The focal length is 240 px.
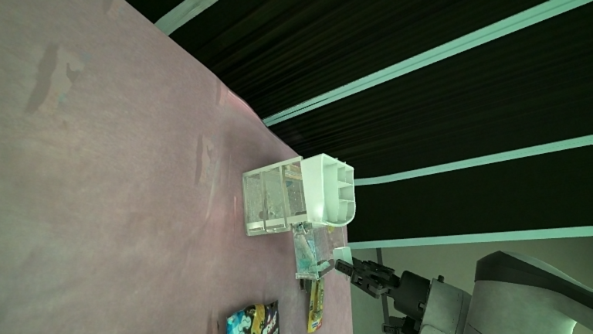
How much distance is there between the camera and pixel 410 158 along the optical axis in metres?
1.143

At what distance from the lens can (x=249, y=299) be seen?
564 millimetres

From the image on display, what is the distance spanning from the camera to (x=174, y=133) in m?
0.495

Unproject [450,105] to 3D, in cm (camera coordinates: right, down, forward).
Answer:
(60.1, -24.0, 92.9)

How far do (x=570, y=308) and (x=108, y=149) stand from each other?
0.630 metres

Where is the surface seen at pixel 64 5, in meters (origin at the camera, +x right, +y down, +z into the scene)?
(-0.369, -0.256, 0.379)

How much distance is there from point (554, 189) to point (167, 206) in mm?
1449

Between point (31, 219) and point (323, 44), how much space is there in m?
0.854

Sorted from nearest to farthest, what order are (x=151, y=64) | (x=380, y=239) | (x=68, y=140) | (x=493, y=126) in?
(x=68, y=140) < (x=151, y=64) < (x=493, y=126) < (x=380, y=239)

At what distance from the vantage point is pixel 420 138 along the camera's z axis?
1060 millimetres

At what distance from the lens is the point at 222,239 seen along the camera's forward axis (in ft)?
1.766

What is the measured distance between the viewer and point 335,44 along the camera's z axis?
2.747 ft

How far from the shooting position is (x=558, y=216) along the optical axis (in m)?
1.046

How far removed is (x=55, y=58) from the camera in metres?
0.355

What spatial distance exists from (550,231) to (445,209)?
41.6 cm

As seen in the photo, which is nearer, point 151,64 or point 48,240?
point 48,240

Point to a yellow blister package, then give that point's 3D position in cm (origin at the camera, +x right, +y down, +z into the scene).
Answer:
(314, 315), at (5.6, 46.0, 74.1)

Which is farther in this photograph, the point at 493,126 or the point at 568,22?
the point at 493,126
